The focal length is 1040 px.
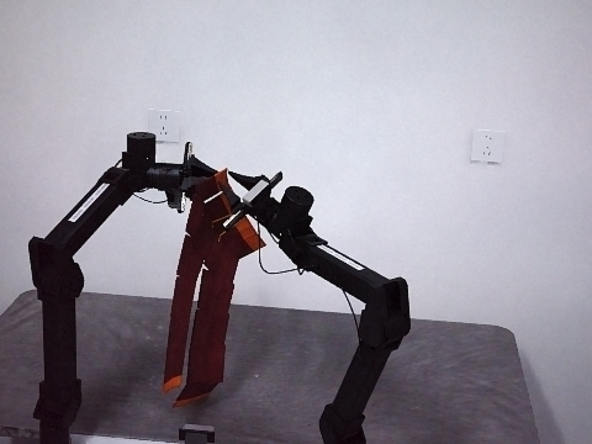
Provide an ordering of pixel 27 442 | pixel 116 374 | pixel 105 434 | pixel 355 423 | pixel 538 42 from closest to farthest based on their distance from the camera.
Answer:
1. pixel 355 423
2. pixel 105 434
3. pixel 116 374
4. pixel 538 42
5. pixel 27 442

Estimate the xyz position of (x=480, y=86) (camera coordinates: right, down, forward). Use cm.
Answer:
(48.7, -35.7, 274.8)

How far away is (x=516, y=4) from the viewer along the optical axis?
2.675 metres

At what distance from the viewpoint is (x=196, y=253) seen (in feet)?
7.402

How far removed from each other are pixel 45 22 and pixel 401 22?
3.093 ft

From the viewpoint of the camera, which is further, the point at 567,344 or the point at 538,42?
the point at 567,344

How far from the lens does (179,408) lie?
239.1 cm

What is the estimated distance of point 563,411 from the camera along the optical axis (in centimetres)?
302.3

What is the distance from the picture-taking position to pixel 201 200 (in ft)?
7.332

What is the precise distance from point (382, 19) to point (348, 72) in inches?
6.51

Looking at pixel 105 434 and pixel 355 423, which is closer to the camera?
pixel 355 423

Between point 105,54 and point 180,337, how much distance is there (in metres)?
0.926

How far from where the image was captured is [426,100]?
9.090ft

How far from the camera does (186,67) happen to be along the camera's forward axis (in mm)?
2793

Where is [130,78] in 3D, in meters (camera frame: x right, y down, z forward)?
(-0.445, -0.386, 2.814)

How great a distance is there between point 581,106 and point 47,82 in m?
1.430

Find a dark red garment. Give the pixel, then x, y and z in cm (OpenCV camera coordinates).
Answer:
[218, 259], at (-17.3, 8.4, 234.9)

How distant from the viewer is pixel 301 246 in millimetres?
2105
